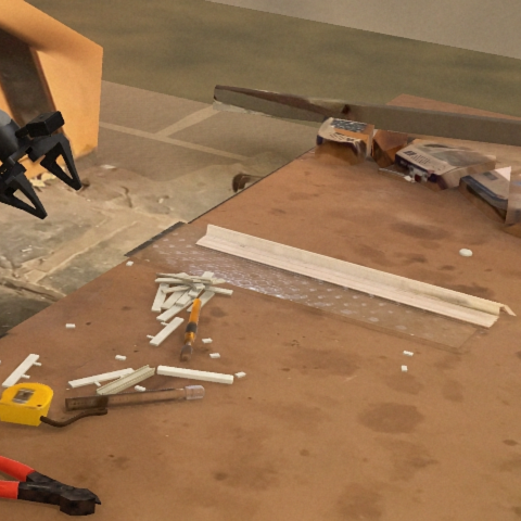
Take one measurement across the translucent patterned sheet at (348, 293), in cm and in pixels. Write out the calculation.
Actual span: about 50.0 cm
Edge pixels: (150, 238), (476, 330)
Apparent span = sqrt((476 - 150)^2 + (330 - 238)^2) = 339 px
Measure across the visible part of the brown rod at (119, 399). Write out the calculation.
Actual span: about 16.6 cm
Edge pixels: (65, 405), (204, 391)
Apparent span = sqrt((204 - 65)^2 + (405 - 391)^2) = 140 px
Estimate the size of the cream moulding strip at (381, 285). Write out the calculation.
Actual span: about 45.1 cm
Edge pixels: (201, 237), (497, 317)
Apparent span = sqrt((497 - 201)^2 + (317 - 237)^2) = 307 px
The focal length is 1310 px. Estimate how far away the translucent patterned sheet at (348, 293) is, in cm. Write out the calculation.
Depth = focal length * actual span / apparent span = 1310 * 50.0 / 339 = 193.2 cm
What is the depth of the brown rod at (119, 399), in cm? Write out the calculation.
Depth = focal length * actual span / apparent span = 1310 * 16.6 / 140 = 155.3 cm
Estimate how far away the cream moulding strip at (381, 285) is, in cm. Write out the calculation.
Depth = focal length * actual span / apparent span = 1310 * 45.1 / 307 = 192.4 cm
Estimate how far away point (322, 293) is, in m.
1.82
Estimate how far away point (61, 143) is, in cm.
201.2
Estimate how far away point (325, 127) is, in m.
2.41
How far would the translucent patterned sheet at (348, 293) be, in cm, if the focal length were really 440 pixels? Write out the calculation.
Depth = focal length * actual span / apparent span = 440 * 50.0 / 339 = 64.9 cm
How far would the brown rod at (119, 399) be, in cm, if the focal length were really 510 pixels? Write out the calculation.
Depth = focal length * actual span / apparent span = 510 * 16.6 / 140 = 60.5 cm
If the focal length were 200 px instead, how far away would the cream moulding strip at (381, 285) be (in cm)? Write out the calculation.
Depth = focal length * actual span / apparent span = 200 * 45.1 / 307 = 29.4 cm
